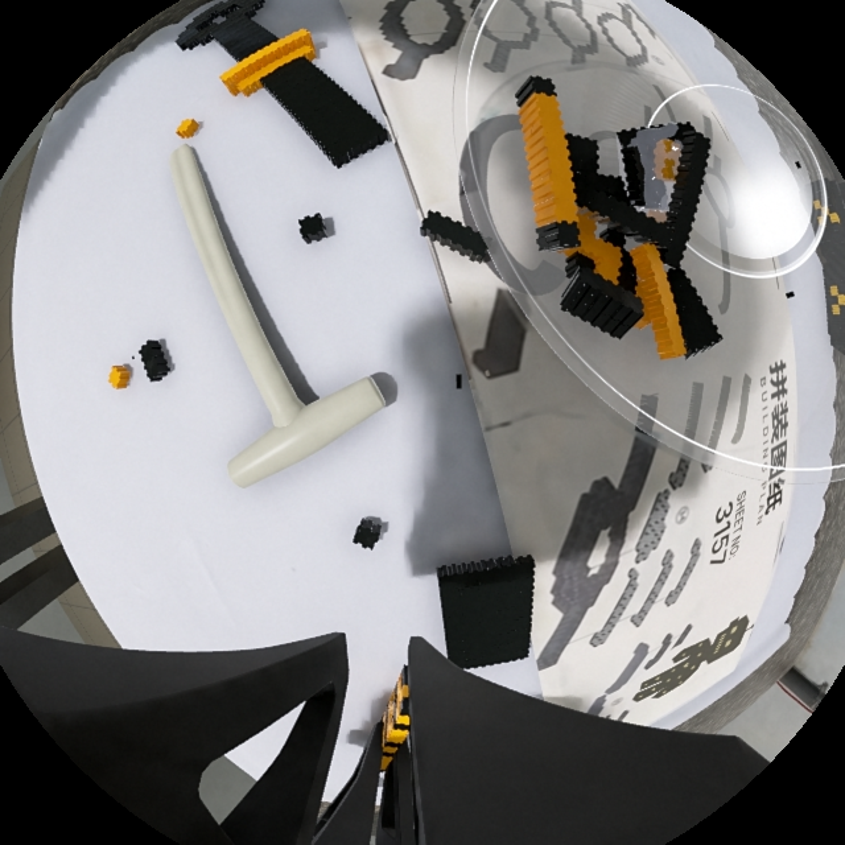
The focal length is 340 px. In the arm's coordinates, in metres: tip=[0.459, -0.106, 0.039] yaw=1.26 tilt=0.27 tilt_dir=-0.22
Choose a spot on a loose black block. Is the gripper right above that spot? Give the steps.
Loose black block: at (160, 367)
Where the gripper would land: (387, 578)
Error right in the image ≈ -0.074 m
Error up in the image ≈ 0.072 m
Image right, in the arm's axes = (cos(yaw), sin(yaw)) = (cos(1.26), sin(1.26)) = (0.306, 0.952)
Image up, in the arm's axes = (-sin(yaw), cos(yaw)) = (-0.952, 0.306)
Move = error right × image right + error up × image up = -0.074 × (0.306, 0.952) + 0.072 × (-0.952, 0.306) = (-0.091, -0.048) m
Goal = tip + move = (0.459, -0.106) + (-0.091, -0.048) = (0.368, -0.154) m
Length of the move = √((-0.091)² + (-0.048)²) = 0.103 m
Lined up (within 0.02 m)? 0.103 ≥ 0.02, so no
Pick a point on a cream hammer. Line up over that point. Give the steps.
Cream hammer: at (297, 424)
Where the gripper would land: (387, 578)
Error right in the image ≈ -0.022 m
Error up in the image ≈ 0.054 m
Image right, in the arm's axes = (cos(yaw), sin(yaw)) = (cos(1.26), sin(1.26)) = (0.306, 0.952)
Image up, in the arm's axes = (-sin(yaw), cos(yaw)) = (-0.952, 0.306)
Move = error right × image right + error up × image up = -0.022 × (0.306, 0.952) + 0.054 × (-0.952, 0.306) = (-0.058, -0.004) m
Goal = tip + move = (0.459, -0.106) + (-0.058, -0.004) = (0.401, -0.110) m
Length of the move = √((-0.058)² + (-0.004)²) = 0.058 m
Lined up before moving (within 0.02 m)? 0.058 ≥ 0.02, so no
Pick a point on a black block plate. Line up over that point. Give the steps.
Black block plate: at (505, 589)
Where the gripper would land: (387, 578)
Error right in the image ≈ 0.040 m
Error up in the image ≈ -0.003 m
Image right, in the arm's axes = (cos(yaw), sin(yaw)) = (cos(1.26), sin(1.26)) = (0.306, 0.952)
Image up, in the arm's axes = (-sin(yaw), cos(yaw)) = (-0.952, 0.306)
Move = error right × image right + error up × image up = 0.040 × (0.306, 0.952) + (-0.003) × (-0.952, 0.306) = (0.015, 0.037) m
Goal = tip + move = (0.459, -0.106) + (0.015, 0.037) = (0.474, -0.069) m
Length of the move = √(0.015² + 0.037²) = 0.040 m
Lined up before moving (within 0.02 m)? 0.040 ≥ 0.02, so no
